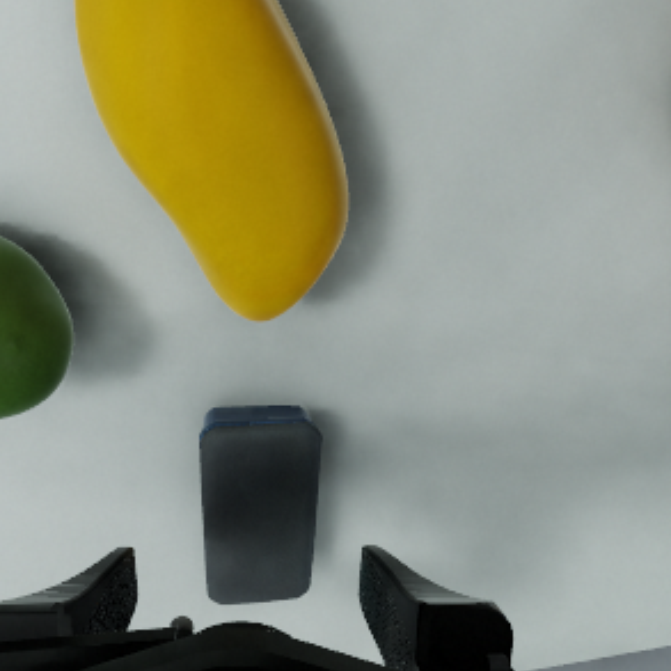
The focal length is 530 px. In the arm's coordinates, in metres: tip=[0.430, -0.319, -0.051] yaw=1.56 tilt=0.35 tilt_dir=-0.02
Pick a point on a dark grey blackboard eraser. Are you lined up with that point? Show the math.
Dark grey blackboard eraser: at (259, 445)
Where the gripper would land: (252, 497)
Offset right in the image ~ 0.004 m
Offset up in the image ~ 0.028 m
Image right, in the arm's axes = (cos(yaw), sin(yaw)) = (cos(1.56), sin(1.56)) = (0.011, 1.000)
Image up, in the arm's axes = (-sin(yaw), cos(yaw)) = (-1.000, 0.011)
Move = offset right * image right + offset up * image up = 0.004 * (0.011, 1.000) + 0.028 * (-1.000, 0.011) = (-0.028, 0.004) m
Target = tip + move = (0.430, -0.319) + (-0.028, 0.004) = (0.402, -0.315) m
Distance to move = sqrt((-0.028)**2 + 0.004**2) = 0.028 m
Lined up (within 0.02 m)? 0.028 >= 0.02, so no
